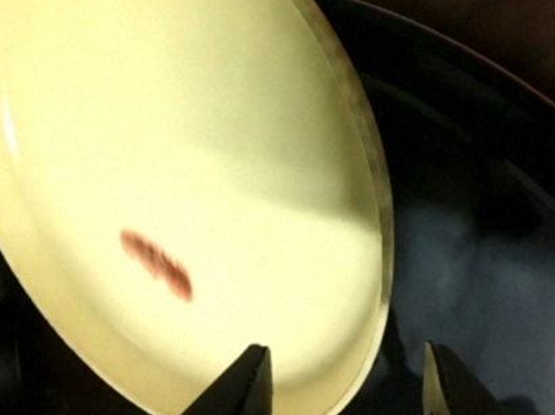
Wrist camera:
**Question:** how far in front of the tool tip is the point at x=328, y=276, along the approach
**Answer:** 5.0 centimetres

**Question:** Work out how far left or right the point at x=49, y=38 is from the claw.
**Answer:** left 10.7 centimetres

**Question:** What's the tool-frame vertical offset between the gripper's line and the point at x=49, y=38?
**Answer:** up 5.0 centimetres

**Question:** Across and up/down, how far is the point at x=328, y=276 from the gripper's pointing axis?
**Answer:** left 0.6 centimetres, then down 1.3 centimetres

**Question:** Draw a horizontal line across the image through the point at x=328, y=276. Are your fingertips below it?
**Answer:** yes

